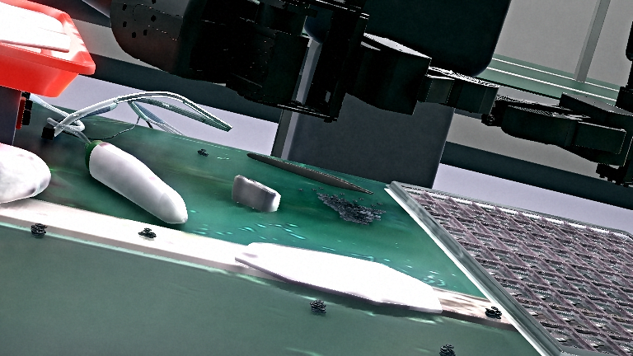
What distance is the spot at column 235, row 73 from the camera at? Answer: roughly 91.1 cm
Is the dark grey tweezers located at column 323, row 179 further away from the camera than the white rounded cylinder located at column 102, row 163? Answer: yes
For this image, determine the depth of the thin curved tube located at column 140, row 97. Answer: roughly 97.2 cm
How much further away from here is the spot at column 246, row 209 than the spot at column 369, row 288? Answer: roughly 15.2 cm
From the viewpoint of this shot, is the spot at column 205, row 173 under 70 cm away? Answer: no
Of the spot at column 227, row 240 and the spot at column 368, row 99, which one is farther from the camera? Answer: the spot at column 368, row 99
